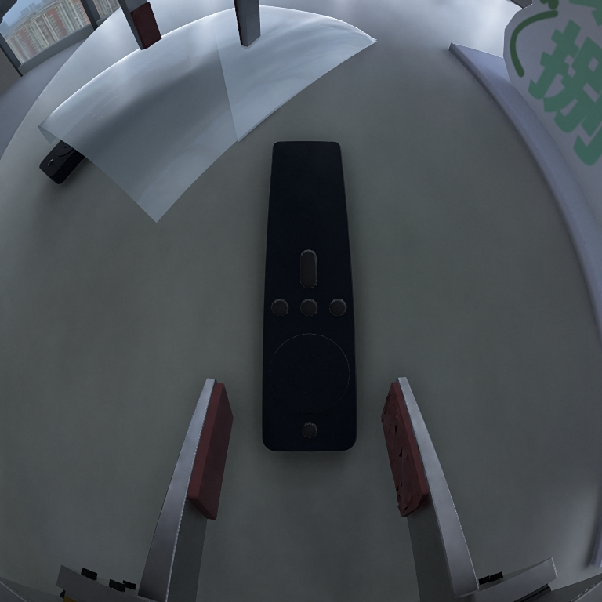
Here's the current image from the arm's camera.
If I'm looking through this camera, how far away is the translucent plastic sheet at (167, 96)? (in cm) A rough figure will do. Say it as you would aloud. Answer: Thirteen centimetres
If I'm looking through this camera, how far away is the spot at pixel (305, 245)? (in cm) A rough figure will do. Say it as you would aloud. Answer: Twelve centimetres
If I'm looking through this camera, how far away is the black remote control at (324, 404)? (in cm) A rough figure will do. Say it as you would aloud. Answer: Eleven centimetres
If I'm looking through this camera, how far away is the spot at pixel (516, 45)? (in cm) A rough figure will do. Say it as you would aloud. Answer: Fifteen centimetres
